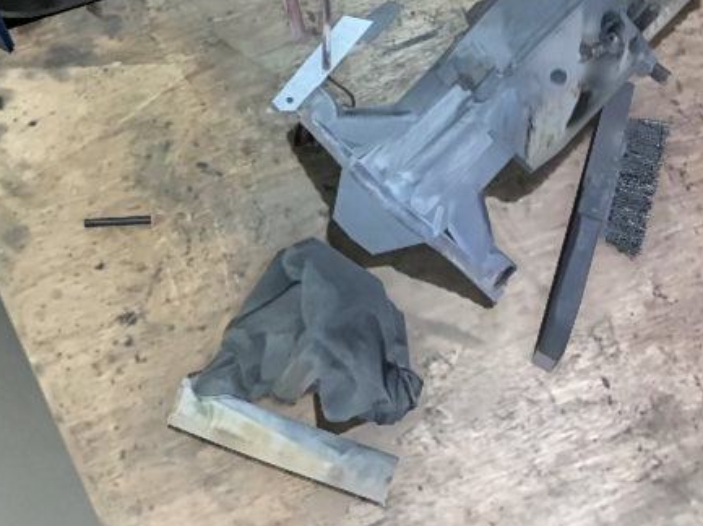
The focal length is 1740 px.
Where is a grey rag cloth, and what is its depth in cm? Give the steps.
Location: (348, 349)
Edges: (243, 303), (401, 418)
Size in the image = sqrt((401 - 243)^2 + (418 - 303)^2) = 195 px
Real size ≈ 12.9 cm
Distance = focal length * real size / size in the image = 1740 * 12.9 / 195 = 115.1 cm
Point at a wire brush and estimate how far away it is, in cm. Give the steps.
Location: (617, 159)
Edges: (568, 221), (642, 241)
Size in the image = sqrt((642 - 568)^2 + (241 - 221)^2) = 77 px
Real size ≈ 5.3 cm
Distance = focal length * real size / size in the image = 1740 * 5.3 / 77 = 119.8 cm
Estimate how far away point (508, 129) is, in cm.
108.5
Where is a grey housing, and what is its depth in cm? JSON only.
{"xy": [427, 140], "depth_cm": 108.8}
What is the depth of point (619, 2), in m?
1.115
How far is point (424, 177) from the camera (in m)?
1.084
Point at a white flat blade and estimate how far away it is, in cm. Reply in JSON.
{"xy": [306, 75], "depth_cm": 122.5}
